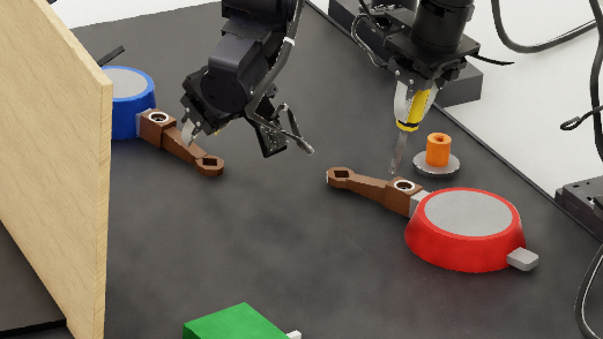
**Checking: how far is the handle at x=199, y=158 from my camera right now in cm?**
300

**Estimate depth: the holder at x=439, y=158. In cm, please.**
303

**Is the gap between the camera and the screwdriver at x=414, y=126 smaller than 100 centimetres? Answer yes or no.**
no

